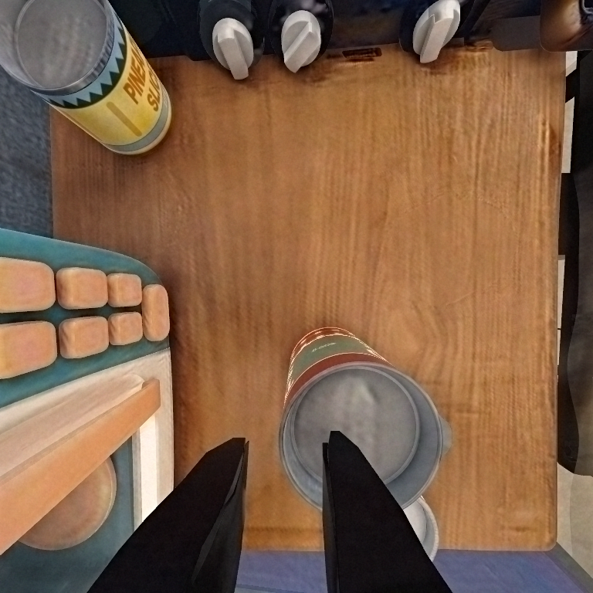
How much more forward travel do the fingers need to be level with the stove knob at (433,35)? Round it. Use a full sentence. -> The stove knob at (433,35) lies ahead of the gripper tips, along the gripper axis, by 0.08 m.
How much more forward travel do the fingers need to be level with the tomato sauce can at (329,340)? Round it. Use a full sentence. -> The tomato sauce can at (329,340) lies ahead of the gripper tips, along the gripper axis, by 0.05 m.
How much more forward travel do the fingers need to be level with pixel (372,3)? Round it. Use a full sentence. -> Pixel (372,3) lies ahead of the gripper tips, along the gripper axis, by 0.07 m.
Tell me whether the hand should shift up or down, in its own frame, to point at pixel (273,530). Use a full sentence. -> In the gripper frame, pointing straight at pixel (273,530) requires the gripper to move down.
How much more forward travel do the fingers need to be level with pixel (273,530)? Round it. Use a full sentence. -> Pixel (273,530) lies ahead of the gripper tips, along the gripper axis, by 0.10 m.
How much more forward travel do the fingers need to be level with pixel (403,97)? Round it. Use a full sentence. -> Pixel (403,97) lies ahead of the gripper tips, along the gripper axis, by 0.10 m.
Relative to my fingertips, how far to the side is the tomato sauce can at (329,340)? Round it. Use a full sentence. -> Taken left-right from the claw, the tomato sauce can at (329,340) is located 0.02 m to the right.
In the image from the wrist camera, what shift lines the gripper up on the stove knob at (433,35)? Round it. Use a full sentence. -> Centering the claw on the stove knob at (433,35) means moving it 0.10 m to the right and 0.23 m up.
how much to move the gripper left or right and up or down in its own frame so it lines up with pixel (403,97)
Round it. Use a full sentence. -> To line the gripper up with pixel (403,97) in its own frame, it should move 0.09 m to the right and 0.21 m up.
